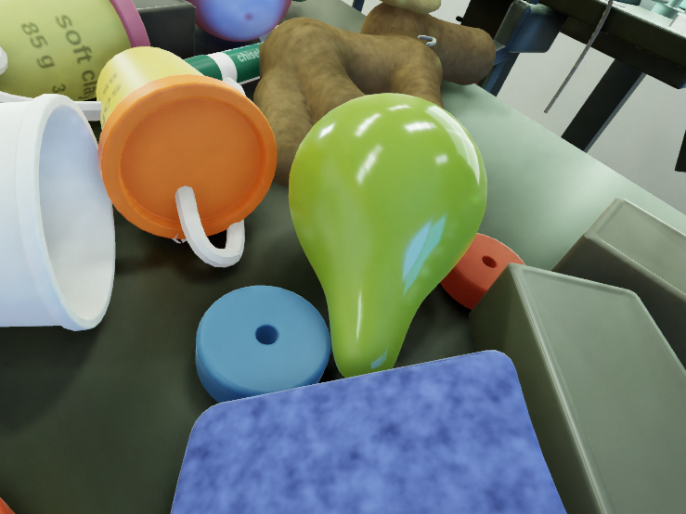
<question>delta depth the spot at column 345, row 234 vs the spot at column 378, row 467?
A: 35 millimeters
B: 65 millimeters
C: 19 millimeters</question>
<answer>A</answer>
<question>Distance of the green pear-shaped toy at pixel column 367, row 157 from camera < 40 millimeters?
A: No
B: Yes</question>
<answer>A</answer>
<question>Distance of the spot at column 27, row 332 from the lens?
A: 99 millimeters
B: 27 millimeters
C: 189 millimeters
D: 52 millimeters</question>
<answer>A</answer>
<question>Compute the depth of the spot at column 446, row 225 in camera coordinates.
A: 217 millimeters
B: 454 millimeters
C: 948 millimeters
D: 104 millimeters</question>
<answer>D</answer>
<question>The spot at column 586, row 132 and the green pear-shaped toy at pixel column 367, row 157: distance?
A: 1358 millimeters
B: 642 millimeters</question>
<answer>A</answer>
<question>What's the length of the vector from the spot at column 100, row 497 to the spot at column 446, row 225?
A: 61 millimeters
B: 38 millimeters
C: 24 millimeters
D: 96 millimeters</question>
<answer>D</answer>
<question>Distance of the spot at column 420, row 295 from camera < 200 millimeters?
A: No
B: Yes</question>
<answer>B</answer>
